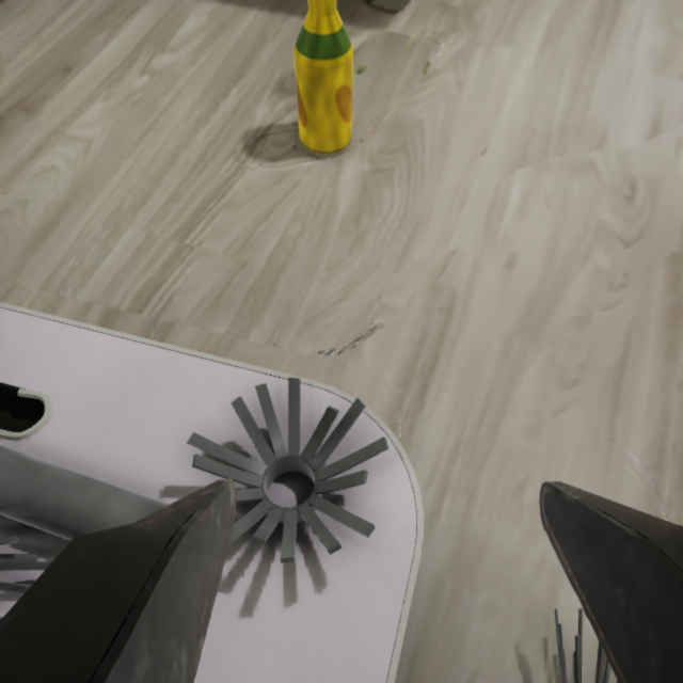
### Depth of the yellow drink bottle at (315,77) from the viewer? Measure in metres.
Its depth is about 0.610 metres.

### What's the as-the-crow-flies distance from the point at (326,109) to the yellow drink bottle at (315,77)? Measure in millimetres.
The distance is about 37 millimetres.

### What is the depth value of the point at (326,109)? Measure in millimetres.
639 millimetres.

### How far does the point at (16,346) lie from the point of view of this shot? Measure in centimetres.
About 26.8 centimetres.

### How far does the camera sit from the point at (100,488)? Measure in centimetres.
21.3 centimetres from the camera.

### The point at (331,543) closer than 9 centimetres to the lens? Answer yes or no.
No.

